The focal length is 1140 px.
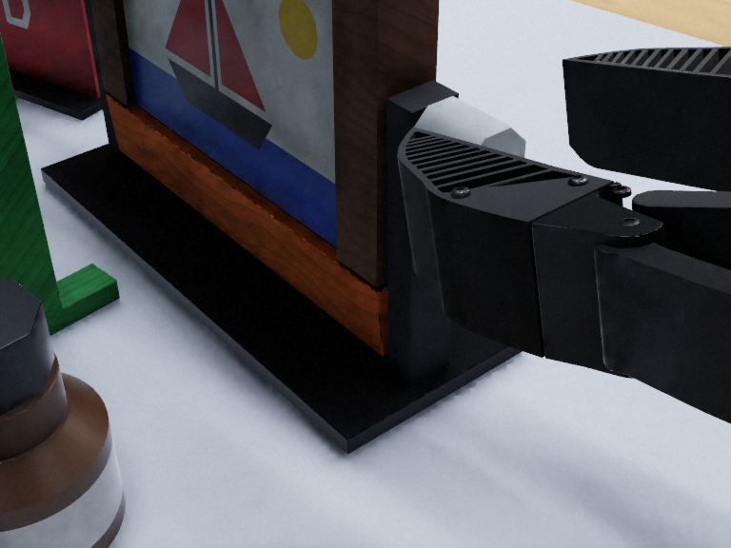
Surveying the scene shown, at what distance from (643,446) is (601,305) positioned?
142 mm

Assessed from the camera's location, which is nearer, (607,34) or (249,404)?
(249,404)

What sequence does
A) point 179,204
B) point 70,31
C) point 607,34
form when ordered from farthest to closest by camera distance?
point 607,34
point 70,31
point 179,204

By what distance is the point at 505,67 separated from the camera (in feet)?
1.684

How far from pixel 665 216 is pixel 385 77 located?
0.354 feet

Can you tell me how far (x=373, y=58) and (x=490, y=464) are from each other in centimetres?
11.7

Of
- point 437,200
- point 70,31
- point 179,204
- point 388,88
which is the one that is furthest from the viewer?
point 70,31

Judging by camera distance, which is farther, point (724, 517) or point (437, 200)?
point (724, 517)

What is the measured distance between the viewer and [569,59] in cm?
27.8

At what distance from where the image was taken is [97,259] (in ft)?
1.310

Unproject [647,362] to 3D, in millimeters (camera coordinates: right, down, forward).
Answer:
(46, 15, 188)

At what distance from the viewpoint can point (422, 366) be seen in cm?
33.2

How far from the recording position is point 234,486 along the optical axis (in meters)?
0.312

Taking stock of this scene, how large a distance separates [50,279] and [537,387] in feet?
0.503

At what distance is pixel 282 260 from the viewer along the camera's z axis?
362 mm

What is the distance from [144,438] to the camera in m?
0.328

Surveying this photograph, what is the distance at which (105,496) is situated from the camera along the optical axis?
0.288 meters

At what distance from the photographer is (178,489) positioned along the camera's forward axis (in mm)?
312

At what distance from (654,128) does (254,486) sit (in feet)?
0.466

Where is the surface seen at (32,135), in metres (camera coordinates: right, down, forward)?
(-0.137, -0.057, 0.471)

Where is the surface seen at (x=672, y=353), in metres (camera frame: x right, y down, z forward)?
(0.049, 0.013, 0.181)

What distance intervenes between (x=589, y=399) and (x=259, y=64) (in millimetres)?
138

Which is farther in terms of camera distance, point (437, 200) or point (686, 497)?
point (686, 497)
